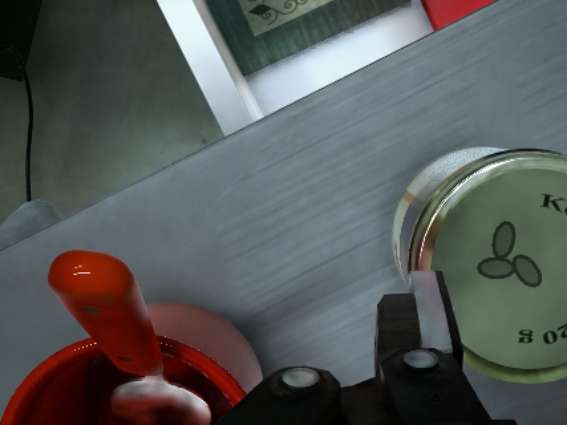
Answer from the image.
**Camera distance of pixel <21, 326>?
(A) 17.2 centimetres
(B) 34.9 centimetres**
(B) 34.9 centimetres

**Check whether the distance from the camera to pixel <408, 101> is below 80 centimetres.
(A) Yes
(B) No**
(A) Yes

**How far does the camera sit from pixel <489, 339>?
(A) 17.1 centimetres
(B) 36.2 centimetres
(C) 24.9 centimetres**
(C) 24.9 centimetres

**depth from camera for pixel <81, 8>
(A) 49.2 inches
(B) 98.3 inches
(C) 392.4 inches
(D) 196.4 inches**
(A) 49.2 inches

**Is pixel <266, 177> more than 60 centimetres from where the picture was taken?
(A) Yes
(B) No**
(B) No

